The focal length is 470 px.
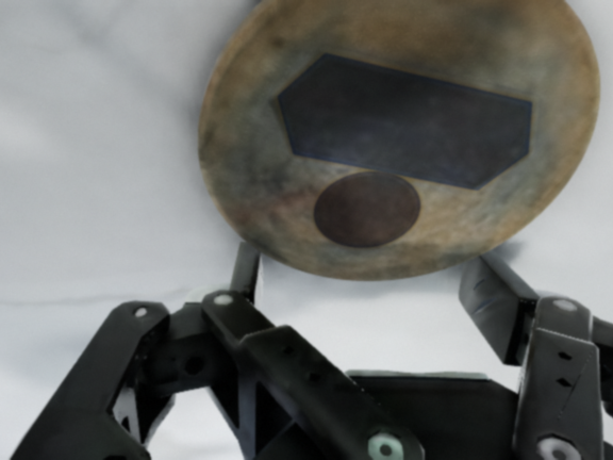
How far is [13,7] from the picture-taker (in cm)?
10.0

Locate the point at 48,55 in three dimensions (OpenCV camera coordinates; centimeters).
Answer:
(-6.2, -4.2, 10.8)

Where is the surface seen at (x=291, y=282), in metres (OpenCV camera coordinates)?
(-0.006, 0.020, 0.174)

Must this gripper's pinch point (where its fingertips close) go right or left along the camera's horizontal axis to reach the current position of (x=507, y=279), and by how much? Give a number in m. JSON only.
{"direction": "right", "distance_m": 0.039}

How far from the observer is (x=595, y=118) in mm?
114

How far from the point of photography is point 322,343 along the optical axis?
0.21 m

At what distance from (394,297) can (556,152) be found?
0.08 m

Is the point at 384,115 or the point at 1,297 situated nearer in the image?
the point at 384,115

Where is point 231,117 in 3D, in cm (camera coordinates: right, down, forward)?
(-1.8, -2.7, 11.0)

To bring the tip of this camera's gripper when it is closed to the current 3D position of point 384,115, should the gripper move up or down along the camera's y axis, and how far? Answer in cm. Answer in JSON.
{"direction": "up", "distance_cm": 3.8}

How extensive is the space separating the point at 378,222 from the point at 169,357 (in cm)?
6.8

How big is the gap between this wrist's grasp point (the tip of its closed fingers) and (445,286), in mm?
35

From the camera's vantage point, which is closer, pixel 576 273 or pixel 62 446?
pixel 62 446

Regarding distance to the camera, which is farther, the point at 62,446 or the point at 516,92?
the point at 516,92

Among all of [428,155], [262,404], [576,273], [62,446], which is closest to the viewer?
[62,446]

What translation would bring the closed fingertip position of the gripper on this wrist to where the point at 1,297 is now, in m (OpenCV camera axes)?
(-0.139, 0.015, 0.006)

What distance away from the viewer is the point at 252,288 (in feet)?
0.41

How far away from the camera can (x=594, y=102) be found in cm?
11.1

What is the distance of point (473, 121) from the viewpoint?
11.4 centimetres

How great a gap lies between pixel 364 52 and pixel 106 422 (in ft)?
0.28

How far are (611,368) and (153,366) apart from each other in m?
0.11

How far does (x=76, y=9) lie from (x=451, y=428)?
0.12 m

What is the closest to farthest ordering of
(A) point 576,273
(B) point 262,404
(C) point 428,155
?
(B) point 262,404 → (C) point 428,155 → (A) point 576,273

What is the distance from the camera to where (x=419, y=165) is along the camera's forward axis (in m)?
0.12

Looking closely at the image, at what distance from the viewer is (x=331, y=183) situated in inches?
4.96

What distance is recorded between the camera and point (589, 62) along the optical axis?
0.10 metres

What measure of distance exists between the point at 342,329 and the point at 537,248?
3.17 inches
